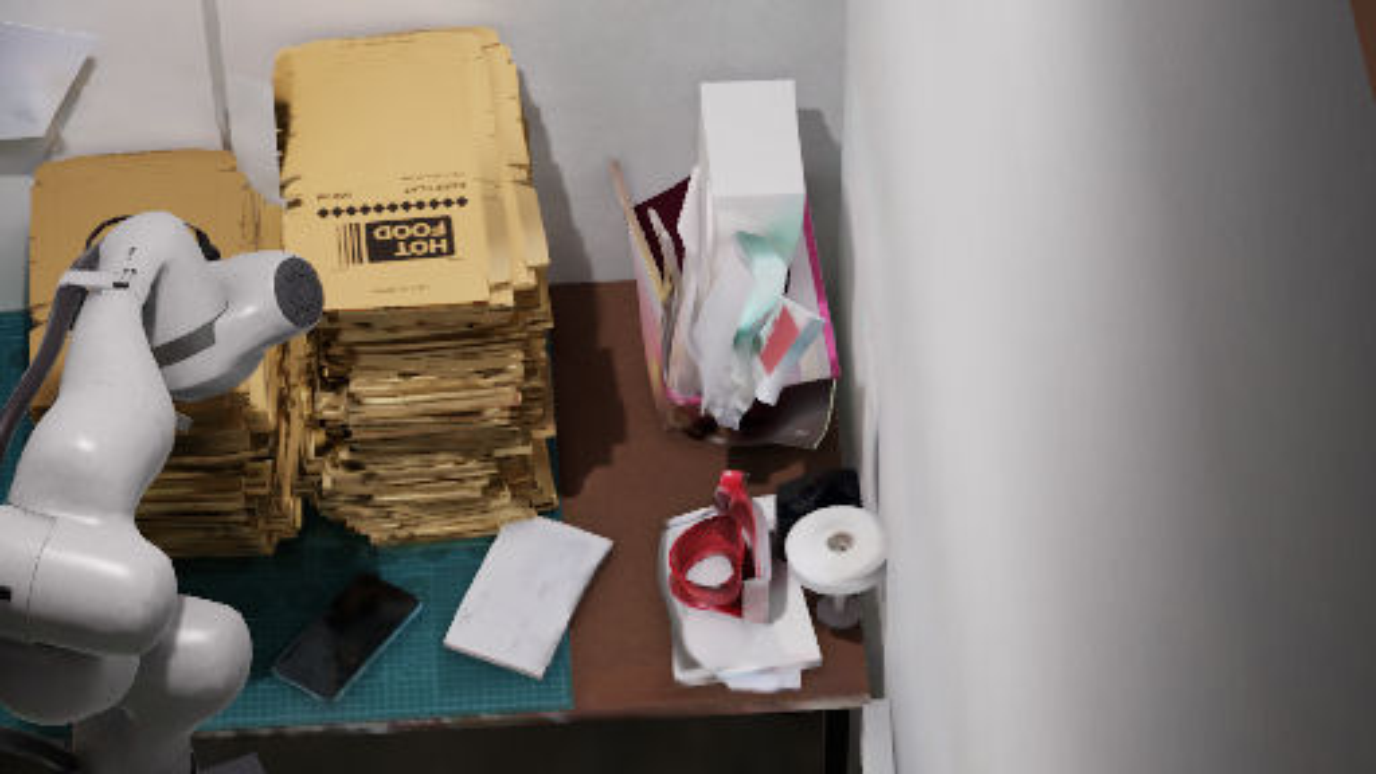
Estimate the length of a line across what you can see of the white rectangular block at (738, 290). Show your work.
True size ~ 35.1 cm
Edges: (719, 83), (749, 408)
Size in the image = sqrt((749 - 719)**2 + (408 - 83)**2) = 326 px
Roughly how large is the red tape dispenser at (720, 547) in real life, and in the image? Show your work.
True size ~ 14.8 cm
Edges: (720, 476), (720, 612)
Size in the image = 612 - 476 = 136 px
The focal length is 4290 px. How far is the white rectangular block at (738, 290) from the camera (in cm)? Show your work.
Depth = focal length * true size / size in the image = 4290 * 35.1 / 326 = 461.9 cm
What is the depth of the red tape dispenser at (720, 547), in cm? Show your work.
Depth = focal length * true size / size in the image = 4290 * 14.8 / 136 = 466.9 cm
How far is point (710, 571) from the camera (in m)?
4.489
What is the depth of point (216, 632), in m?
3.980
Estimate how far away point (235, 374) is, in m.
4.023
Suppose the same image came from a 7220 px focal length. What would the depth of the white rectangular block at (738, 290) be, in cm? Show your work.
Depth = focal length * true size / size in the image = 7220 * 35.1 / 326 = 777.4 cm
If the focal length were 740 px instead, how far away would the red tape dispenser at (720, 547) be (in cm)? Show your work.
Depth = focal length * true size / size in the image = 740 * 14.8 / 136 = 80.5 cm
